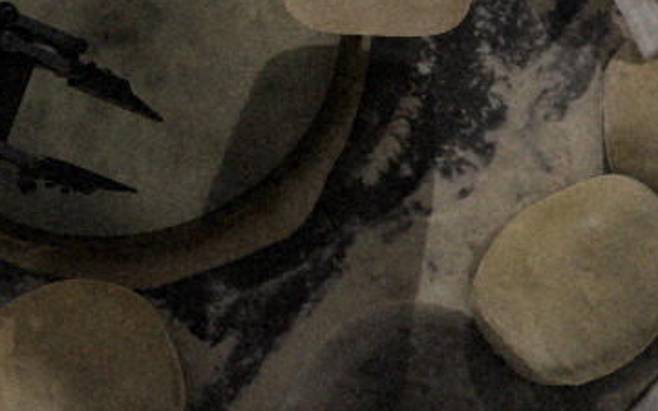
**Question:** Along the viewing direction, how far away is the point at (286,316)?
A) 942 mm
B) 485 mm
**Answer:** A

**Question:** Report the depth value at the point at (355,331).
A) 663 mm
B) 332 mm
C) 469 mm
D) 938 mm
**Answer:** D

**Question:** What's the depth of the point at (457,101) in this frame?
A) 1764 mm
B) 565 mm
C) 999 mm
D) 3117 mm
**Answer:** C

